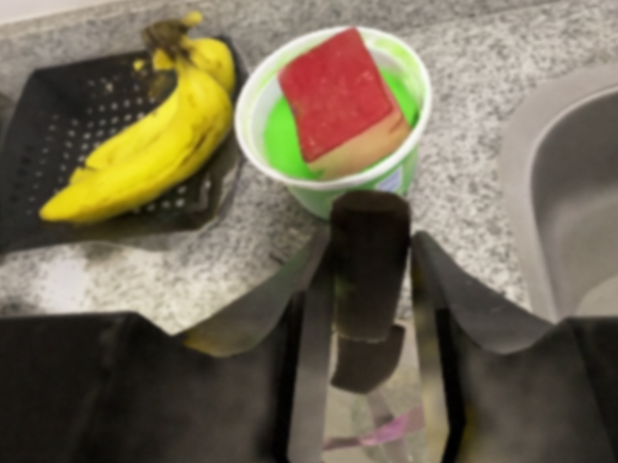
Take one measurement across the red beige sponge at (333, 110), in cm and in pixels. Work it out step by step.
Actual size ≈ 7.2 cm
Endpoints: (296, 131), (385, 81)
Size in the image = √((385 − 296)² + (131 − 81)²) = 102 px
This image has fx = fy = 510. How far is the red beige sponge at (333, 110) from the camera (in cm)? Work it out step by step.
Distance from the camera = focal length × actual size ÷ size in the image = 510 × 7.2 ÷ 102 = 36.0 cm
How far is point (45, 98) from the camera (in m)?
0.519
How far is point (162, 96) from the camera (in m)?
0.520
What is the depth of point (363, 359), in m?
0.187
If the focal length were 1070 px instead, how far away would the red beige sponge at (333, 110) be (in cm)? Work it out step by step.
Distance from the camera = focal length × actual size ÷ size in the image = 1070 × 7.2 ÷ 102 = 75.5 cm
